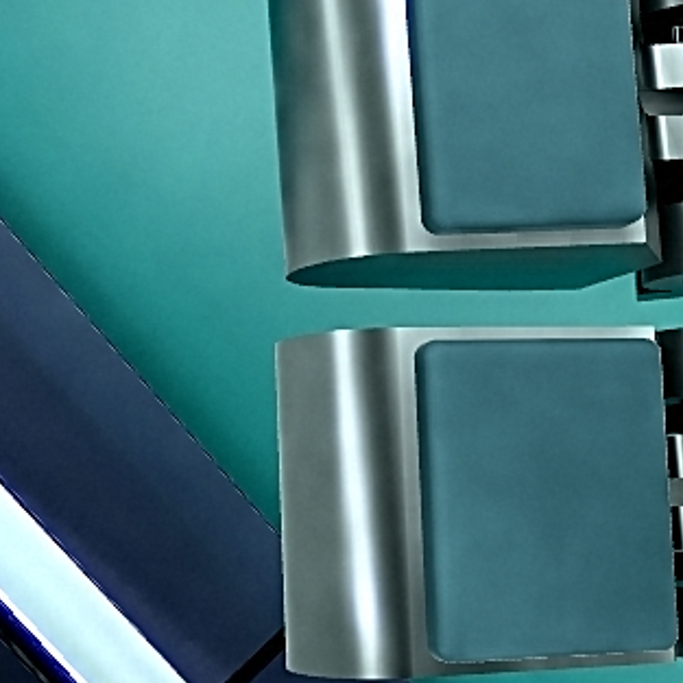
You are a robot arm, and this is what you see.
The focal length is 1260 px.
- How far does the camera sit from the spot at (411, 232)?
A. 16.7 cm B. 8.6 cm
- B.
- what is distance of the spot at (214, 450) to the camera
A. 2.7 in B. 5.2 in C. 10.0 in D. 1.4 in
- C.
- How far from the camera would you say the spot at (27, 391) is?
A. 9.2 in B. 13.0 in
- A.
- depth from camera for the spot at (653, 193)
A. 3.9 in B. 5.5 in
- A.
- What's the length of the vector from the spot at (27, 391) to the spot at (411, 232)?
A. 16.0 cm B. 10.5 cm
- A.
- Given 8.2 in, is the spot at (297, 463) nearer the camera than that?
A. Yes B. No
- A.
